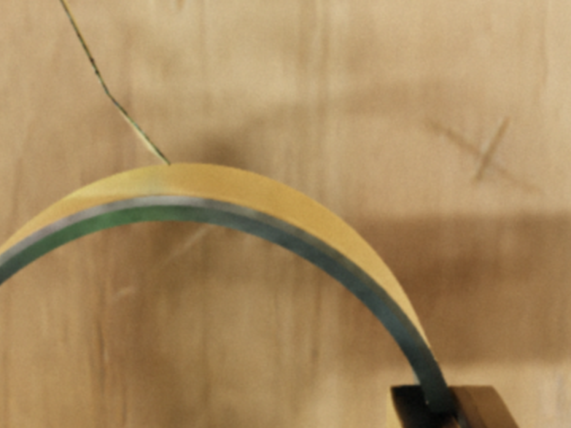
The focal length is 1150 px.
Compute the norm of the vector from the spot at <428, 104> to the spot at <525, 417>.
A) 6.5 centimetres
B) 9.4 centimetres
A)
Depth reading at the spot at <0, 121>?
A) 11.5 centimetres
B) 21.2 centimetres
B)
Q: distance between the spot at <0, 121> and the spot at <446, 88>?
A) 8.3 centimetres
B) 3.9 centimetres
A)
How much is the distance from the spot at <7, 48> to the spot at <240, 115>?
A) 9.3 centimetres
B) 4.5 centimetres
B)
